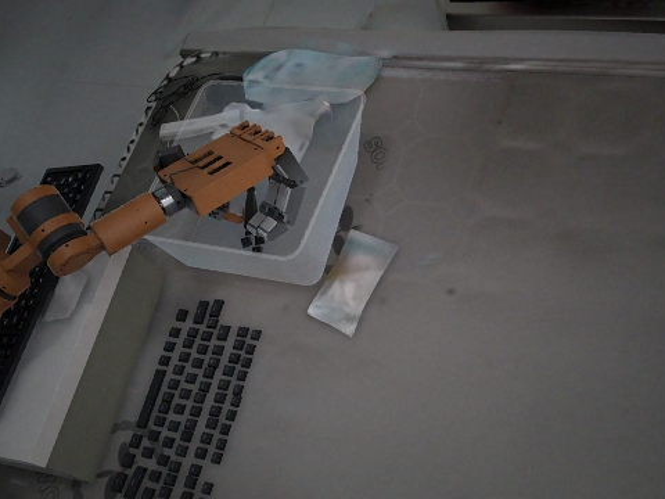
Checking: how far is the white sachet at pixel (348, 304) from my camera right now? (in metres)
It's roughly 1.112 m from the lens.
Work out how far the spot at (259, 56) is from the camera's viewpoint. (in metres)
Roughly 1.432 m from the viewpoint.
Say which is nearer to the lens: the spot at (222, 329) or the spot at (76, 72).
The spot at (222, 329) is closer.
When you look at this photo, can you tell me which of the two, the spot at (563, 225) or the spot at (578, 444), is positioned farther away from the camera that took it?
The more distant is the spot at (563, 225).
How much distance separates the camera from the spot at (329, 366)? (in metres)
1.083 m from the camera.
